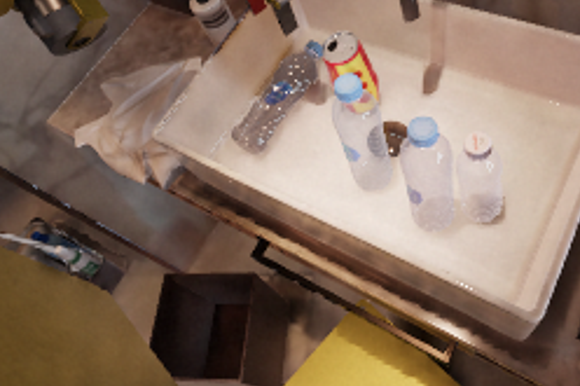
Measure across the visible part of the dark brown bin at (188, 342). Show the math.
Real size ≈ 36.4 cm
Edges: (152, 327), (287, 333)
Apparent size = √((287 - 152)² + (333 - 327)²) = 135 px
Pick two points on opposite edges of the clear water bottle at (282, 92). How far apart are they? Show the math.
Real size ≈ 20.6 cm
Edges: (242, 146), (313, 51)
Apparent size = √((313 - 242)² + (146 - 51)²) = 119 px
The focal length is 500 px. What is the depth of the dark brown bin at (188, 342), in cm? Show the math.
Depth = focal length · real size / apparent size = 500 · 36.4 / 135 = 134.8 cm
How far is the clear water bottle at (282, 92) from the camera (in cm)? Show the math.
Depth = focal length · real size / apparent size = 500 · 20.6 / 119 = 86.6 cm
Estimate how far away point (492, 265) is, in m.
0.669
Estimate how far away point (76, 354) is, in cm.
26.7
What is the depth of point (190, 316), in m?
1.401
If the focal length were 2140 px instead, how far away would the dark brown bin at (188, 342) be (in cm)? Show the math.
Depth = focal length · real size / apparent size = 2140 · 36.4 / 135 = 577.0 cm
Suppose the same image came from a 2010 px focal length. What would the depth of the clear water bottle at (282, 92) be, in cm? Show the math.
Depth = focal length · real size / apparent size = 2010 · 20.6 / 119 = 347.9 cm
